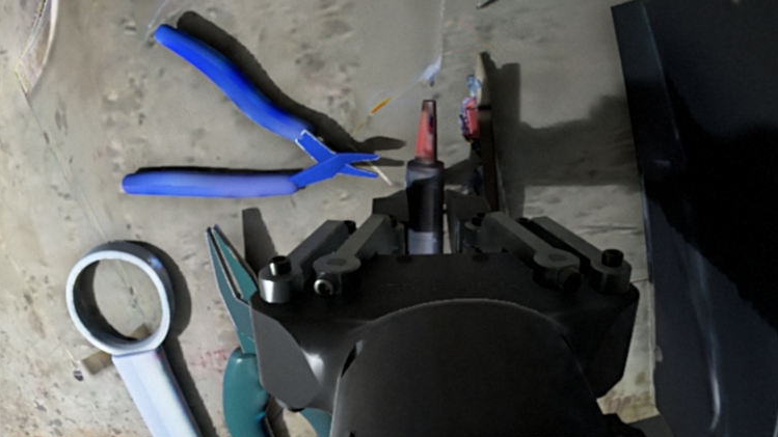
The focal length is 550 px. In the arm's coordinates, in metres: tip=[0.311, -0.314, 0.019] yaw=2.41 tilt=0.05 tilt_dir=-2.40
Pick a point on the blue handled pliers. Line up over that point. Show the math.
Blue handled pliers: at (264, 184)
Where the gripper would land: (420, 186)
Error right in the picture ≈ -0.071 m
Error up in the picture ≈ 0.005 m
Picture right, in the arm's axes = (cos(yaw), sin(yaw)) = (cos(2.41), sin(2.41)) = (-0.744, 0.668)
Picture up, in the arm's axes = (-sin(yaw), cos(yaw)) = (-0.668, -0.744)
Move = error right × picture right + error up × picture up = -0.071 × (-0.744, 0.668) + 0.005 × (-0.668, -0.744) = (0.049, -0.051) m
Goal = tip + move = (0.311, -0.314) + (0.049, -0.051) = (0.360, -0.365) m
Length of the move = √(0.049² + (-0.051)²) = 0.071 m
Lined up before the move (within 0.02 m)? 0.071 ≥ 0.02, so no
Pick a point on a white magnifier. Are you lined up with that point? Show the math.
White magnifier: at (106, 305)
Where the gripper would land: (420, 186)
Error right in the picture ≈ -0.165 m
Error up in the picture ≈ -0.058 m
Picture right, in the arm's axes = (cos(yaw), sin(yaw)) = (cos(2.41), sin(2.41)) = (-0.744, 0.668)
Picture up, in the arm's axes = (-sin(yaw), cos(yaw)) = (-0.668, -0.744)
Move = error right × picture right + error up × picture up = -0.165 × (-0.744, 0.668) + (-0.058) × (-0.668, -0.744) = (0.162, -0.067) m
Goal = tip + move = (0.311, -0.314) + (0.162, -0.067) = (0.473, -0.381) m
Length of the move = √(0.162² + (-0.067)²) = 0.175 m
Lined up (within 0.02 m)? 0.175 ≥ 0.02, so no
